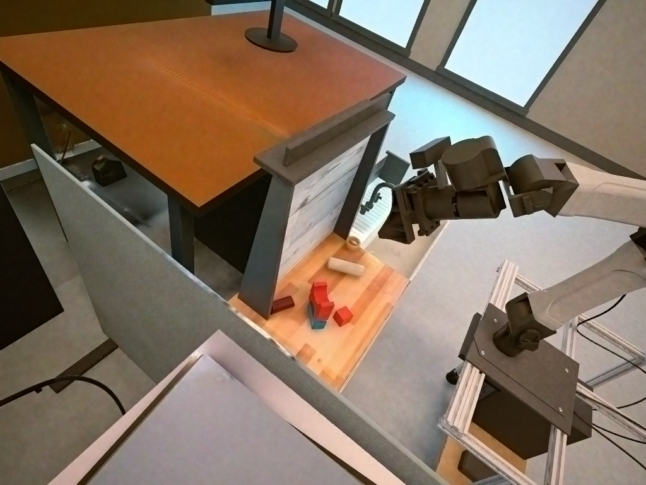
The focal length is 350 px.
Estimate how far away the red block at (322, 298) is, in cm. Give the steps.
True span ≈ 6.8 cm
Edge pixels: (317, 282), (327, 313)
Span in pixels = √((327 - 317)² + (313 - 282)²) = 33 px
Depth = focal length × true span / span in pixels = 350 × 6.8 / 33 = 72.1 cm
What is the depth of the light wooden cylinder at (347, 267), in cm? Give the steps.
True span ≈ 9.2 cm
Edge pixels: (328, 262), (363, 271)
Span in pixels = √((363 - 328)² + (271 - 262)²) = 36 px
Depth = focal length × true span / span in pixels = 350 × 9.2 / 36 = 89.4 cm
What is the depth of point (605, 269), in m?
0.58
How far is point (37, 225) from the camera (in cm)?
137.0
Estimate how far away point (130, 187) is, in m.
1.63
